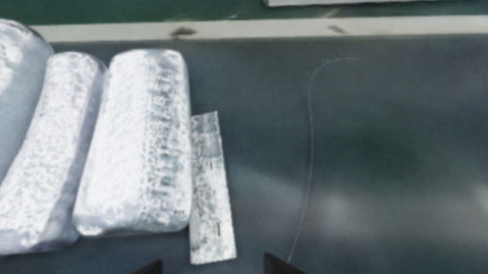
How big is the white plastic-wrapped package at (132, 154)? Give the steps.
Real span ≈ 15.9 cm
Opposite edges: (132, 50), (132, 235)
Span in the image = 235 - 50 = 185 px
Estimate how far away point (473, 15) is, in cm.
26.3
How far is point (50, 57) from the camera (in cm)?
17.9
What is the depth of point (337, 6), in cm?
28.7
